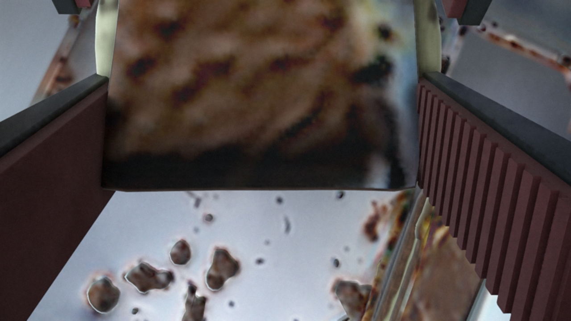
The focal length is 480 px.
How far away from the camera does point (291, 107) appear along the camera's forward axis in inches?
4.07

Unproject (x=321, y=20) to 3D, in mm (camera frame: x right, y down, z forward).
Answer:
(8, -31, 108)

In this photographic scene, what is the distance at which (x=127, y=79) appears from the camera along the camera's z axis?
0.328ft

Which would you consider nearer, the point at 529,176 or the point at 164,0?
the point at 529,176

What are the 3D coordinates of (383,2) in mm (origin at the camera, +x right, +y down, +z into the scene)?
(23, -36, 111)

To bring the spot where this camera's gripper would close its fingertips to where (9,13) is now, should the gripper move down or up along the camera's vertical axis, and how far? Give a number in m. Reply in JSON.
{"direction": "up", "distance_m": 0.051}

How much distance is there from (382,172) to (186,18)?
0.054 metres

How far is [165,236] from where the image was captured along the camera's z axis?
19.8 centimetres

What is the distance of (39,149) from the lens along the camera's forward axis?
0.230 feet

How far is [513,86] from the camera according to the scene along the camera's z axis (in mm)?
208

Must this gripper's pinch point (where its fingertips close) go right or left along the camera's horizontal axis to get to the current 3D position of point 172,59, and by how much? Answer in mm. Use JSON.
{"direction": "left", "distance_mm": 20}

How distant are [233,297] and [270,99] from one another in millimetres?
117

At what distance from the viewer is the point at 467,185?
0.080 metres

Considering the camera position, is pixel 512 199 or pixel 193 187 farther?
pixel 193 187

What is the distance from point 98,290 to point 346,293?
0.325 feet

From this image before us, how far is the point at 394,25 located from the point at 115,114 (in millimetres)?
65

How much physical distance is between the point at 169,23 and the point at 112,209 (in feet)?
0.384

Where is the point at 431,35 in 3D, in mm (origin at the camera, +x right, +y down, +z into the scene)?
(35, -30, 116)

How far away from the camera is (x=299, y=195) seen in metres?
0.201

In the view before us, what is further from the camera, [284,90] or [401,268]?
[401,268]

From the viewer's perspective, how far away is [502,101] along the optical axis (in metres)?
0.207

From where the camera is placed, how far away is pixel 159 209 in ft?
0.654

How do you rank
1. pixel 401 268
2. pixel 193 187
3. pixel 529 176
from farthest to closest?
pixel 401 268 > pixel 193 187 > pixel 529 176

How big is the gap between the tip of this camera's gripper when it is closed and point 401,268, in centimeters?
9.7

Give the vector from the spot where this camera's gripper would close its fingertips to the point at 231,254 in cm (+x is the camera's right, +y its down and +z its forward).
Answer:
(-1.8, 5.1, 7.4)

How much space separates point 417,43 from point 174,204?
0.406 ft

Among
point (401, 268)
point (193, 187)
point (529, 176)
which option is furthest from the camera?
point (401, 268)
